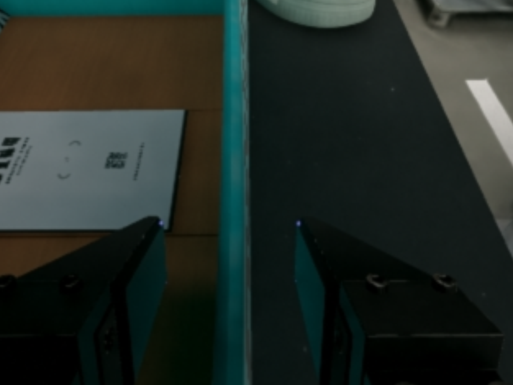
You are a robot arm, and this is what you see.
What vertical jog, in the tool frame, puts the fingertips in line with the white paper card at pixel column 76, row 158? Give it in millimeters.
Down by 20 millimetres.
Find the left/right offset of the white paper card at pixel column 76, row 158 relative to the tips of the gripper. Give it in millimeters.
Left by 126 millimetres.
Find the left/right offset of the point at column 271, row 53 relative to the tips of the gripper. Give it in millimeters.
Right by 31 millimetres.
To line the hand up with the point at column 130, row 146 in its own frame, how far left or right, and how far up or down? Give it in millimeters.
Left by 86 millimetres; down by 13 millimetres.
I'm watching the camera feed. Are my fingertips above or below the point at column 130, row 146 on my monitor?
Below.
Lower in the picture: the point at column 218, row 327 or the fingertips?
The point at column 218, row 327.
